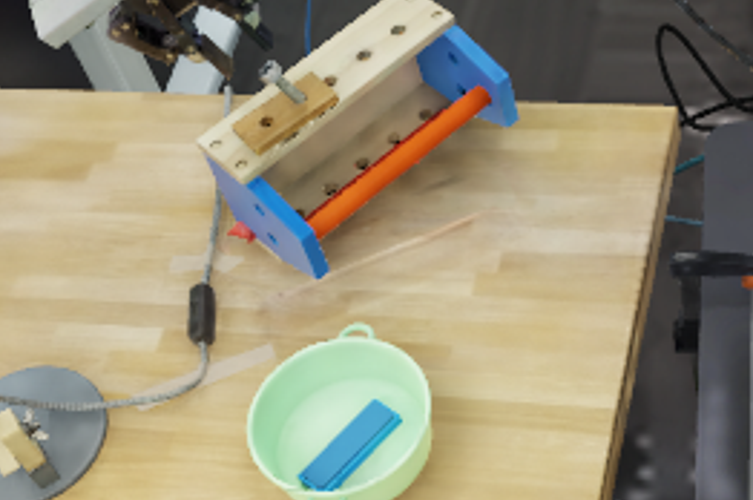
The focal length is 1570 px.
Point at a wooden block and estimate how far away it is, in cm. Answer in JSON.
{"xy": [291, 113], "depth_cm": 137.3}
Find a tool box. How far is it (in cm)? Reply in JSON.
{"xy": [461, 84], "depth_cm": 147.1}
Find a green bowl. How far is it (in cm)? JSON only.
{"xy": [308, 395], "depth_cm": 135.8}
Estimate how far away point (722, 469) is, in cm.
126.4
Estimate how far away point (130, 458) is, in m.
1.37
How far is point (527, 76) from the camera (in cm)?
260.1
